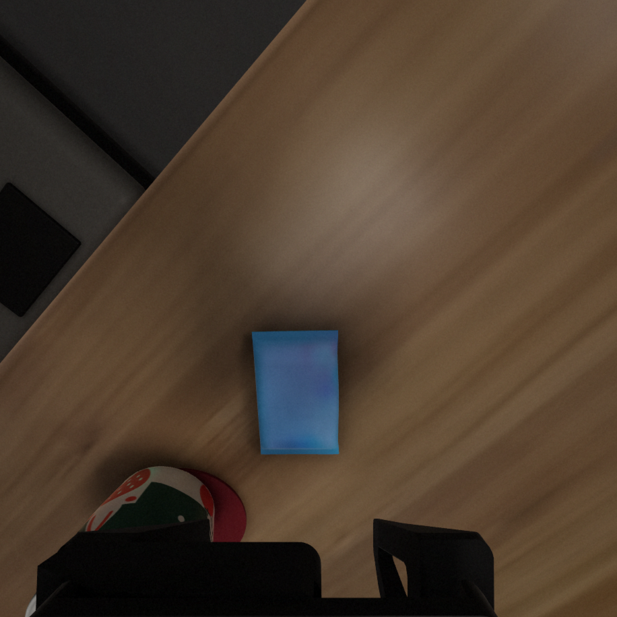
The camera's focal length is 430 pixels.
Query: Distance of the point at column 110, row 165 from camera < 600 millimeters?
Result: No
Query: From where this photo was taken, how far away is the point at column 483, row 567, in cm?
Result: Around 11.5 centimeters
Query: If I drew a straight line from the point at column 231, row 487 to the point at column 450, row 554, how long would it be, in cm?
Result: Around 22.2 centimeters
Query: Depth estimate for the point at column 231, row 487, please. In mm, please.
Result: Around 306 millimeters
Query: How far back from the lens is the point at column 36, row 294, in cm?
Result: Around 80.8 centimeters
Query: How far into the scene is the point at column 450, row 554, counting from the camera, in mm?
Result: Around 115 millimeters
